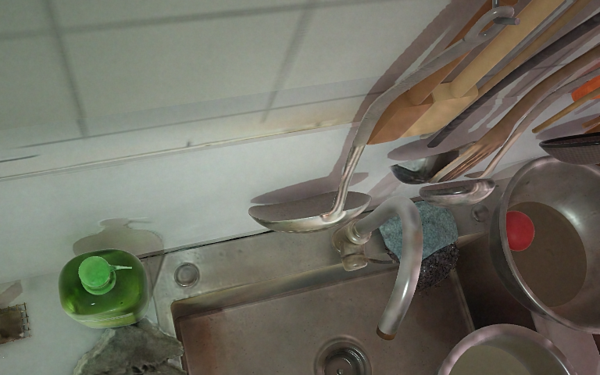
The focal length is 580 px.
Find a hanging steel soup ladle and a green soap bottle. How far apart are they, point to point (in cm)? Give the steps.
Hanging steel soup ladle: pixel (445, 194), depth: about 66.7 cm
Green soap bottle: pixel (99, 277), depth: about 59.8 cm
Difference across the image: about 38.7 cm
Depth difference = 66.7 - 59.8 = 6.9 cm
Straight-line distance = sqrt(difference across the image^2 + depth difference^2) = sqrt(38.7^2 + 6.9^2) = 39.3 cm
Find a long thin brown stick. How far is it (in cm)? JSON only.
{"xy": [590, 94], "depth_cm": 60.5}
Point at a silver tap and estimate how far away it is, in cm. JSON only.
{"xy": [392, 317], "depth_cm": 66.7}
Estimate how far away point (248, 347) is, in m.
1.079
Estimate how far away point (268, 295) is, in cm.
110.4
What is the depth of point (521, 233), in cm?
99.3
